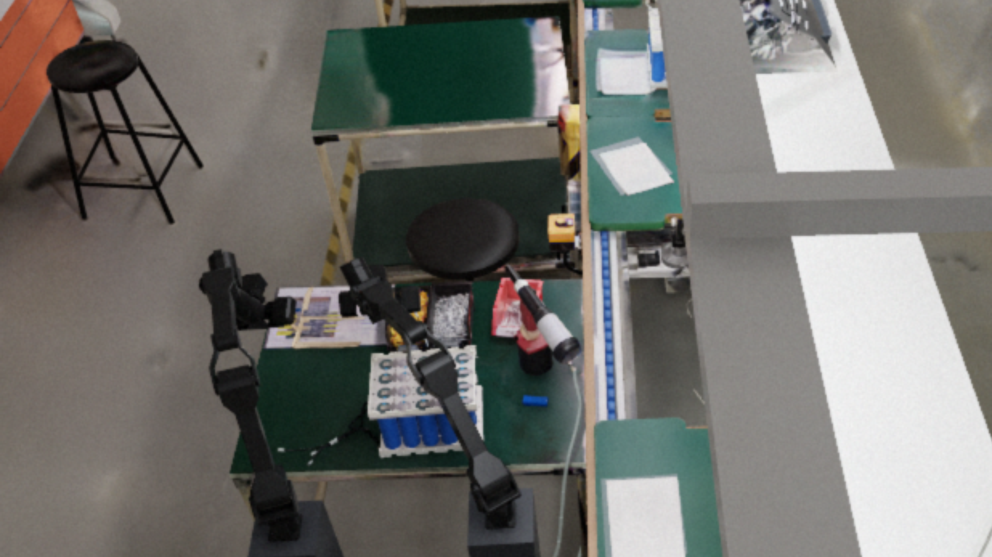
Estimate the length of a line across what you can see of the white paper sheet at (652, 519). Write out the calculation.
Real span ≈ 16.4 cm
Edge pixels: (603, 523), (681, 517)
Span in pixels = √((681 - 603)² + (523 - 517)²) = 78 px
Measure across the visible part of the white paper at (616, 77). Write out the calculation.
Real span ≈ 19.2 cm
Edge pixels: (587, 80), (648, 74)
Span in pixels = √((648 - 587)² + (80 - 74)²) = 61 px
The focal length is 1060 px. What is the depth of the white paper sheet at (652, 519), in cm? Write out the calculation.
Distance from the camera = focal length · real span / span in pixels = 1060 · 16.4 / 78 = 222.9 cm
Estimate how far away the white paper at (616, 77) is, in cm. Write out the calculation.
Distance from the camera = focal length · real span / span in pixels = 1060 · 19.2 / 61 = 333.6 cm
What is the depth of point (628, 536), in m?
2.192
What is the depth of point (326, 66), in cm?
346.5
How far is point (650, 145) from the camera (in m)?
3.100
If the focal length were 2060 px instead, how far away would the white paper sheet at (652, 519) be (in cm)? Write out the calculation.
Distance from the camera = focal length · real span / span in pixels = 2060 · 16.4 / 78 = 433.1 cm
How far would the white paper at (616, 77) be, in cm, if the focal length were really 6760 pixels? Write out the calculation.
Distance from the camera = focal length · real span / span in pixels = 6760 · 19.2 / 61 = 2127.7 cm
